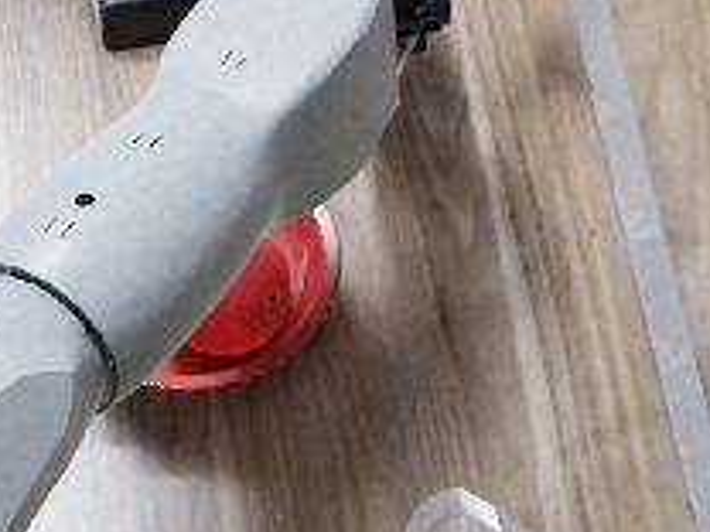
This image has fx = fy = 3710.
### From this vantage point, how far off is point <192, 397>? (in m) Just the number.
2.06

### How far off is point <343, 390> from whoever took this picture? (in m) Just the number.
2.06

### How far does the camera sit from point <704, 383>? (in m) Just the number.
2.06

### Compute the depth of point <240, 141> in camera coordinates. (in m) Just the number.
1.85

